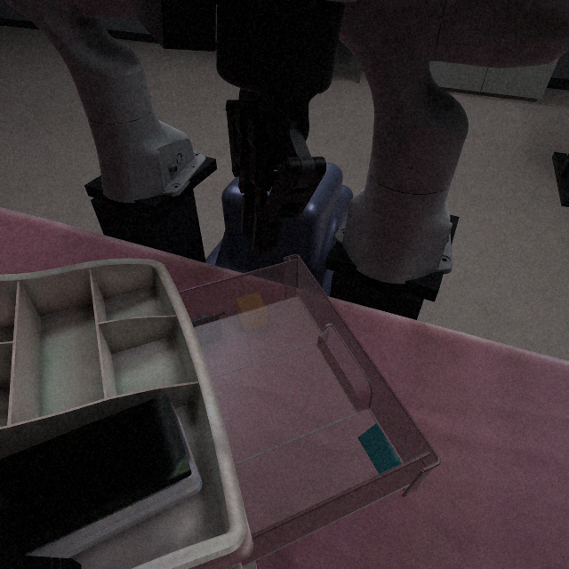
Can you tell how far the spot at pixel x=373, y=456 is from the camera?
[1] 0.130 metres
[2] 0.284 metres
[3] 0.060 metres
[2] 0.284 metres
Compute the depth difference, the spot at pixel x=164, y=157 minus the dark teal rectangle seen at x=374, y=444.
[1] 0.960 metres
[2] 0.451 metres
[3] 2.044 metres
[2] 0.451 metres
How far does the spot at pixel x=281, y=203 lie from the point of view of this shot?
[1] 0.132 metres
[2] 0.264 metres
[2] 0.264 metres
